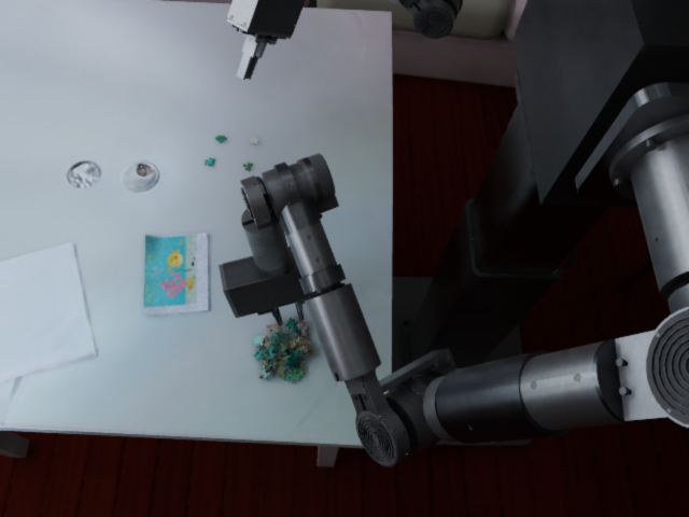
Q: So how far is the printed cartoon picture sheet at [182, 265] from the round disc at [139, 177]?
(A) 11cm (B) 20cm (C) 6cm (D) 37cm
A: B
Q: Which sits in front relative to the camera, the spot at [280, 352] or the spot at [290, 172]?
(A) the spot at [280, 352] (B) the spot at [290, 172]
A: B
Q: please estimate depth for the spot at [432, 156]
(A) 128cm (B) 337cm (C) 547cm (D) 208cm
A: D
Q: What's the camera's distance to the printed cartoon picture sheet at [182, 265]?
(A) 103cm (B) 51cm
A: A
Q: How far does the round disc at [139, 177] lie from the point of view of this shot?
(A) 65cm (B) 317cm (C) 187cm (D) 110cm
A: D
